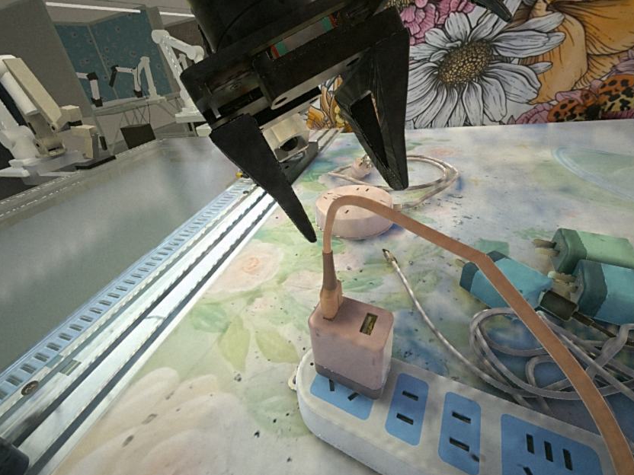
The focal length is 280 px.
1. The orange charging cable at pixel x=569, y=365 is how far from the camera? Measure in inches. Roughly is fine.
3 inches.
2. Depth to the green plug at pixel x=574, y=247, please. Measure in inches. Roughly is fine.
10 inches.
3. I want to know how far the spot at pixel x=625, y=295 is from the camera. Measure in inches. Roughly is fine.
8 inches.
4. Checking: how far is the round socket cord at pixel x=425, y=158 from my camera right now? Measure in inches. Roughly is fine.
21 inches.
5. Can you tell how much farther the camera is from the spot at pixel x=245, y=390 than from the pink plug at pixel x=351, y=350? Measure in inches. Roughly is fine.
2 inches.
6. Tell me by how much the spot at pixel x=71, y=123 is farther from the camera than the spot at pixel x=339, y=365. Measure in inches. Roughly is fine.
20 inches.
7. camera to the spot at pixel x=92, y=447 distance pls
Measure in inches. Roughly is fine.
7 inches.
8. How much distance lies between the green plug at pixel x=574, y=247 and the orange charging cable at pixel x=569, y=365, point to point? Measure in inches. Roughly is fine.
9 inches.
